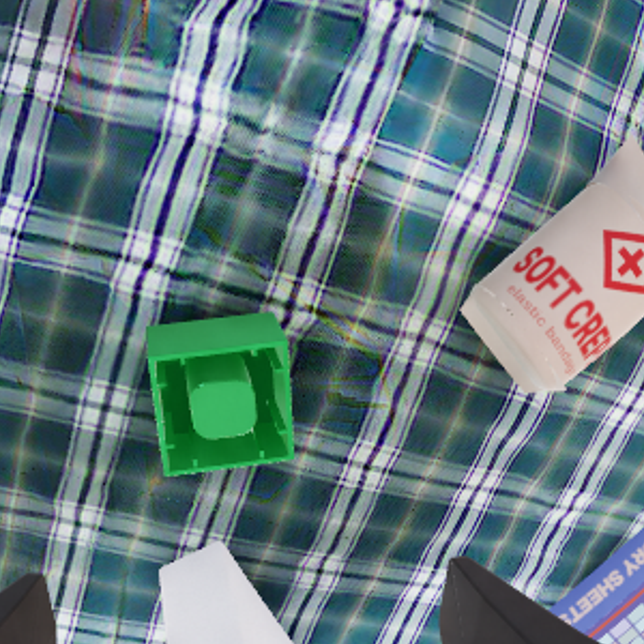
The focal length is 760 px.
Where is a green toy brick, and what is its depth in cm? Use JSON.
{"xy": [243, 381], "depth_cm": 17.0}
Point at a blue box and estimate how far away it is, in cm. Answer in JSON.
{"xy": [640, 591], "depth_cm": 22.2}
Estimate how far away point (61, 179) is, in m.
0.174
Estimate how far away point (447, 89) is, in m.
0.177
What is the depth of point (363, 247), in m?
0.192
